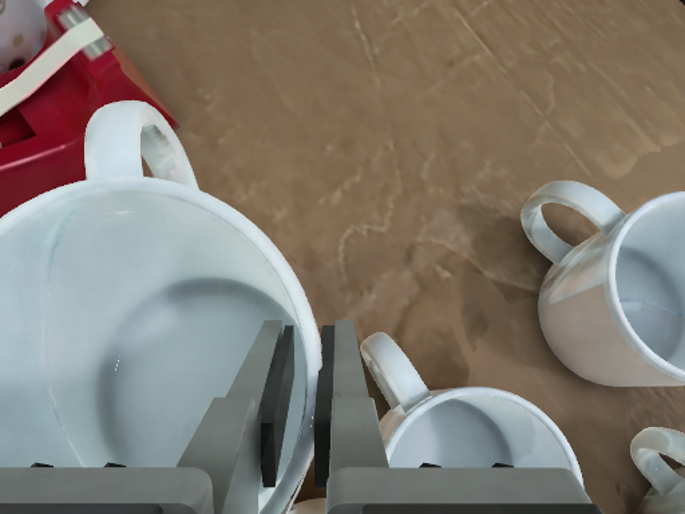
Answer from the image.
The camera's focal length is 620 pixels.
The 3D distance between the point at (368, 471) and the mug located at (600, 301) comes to 23 cm.
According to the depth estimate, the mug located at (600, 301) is 27 cm from the camera.
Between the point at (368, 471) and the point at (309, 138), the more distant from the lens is the point at (309, 138).
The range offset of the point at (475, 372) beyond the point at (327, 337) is 21 cm.
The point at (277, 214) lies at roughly 37 cm from the camera.
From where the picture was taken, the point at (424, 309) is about 36 cm away.
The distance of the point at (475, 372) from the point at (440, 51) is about 20 cm.
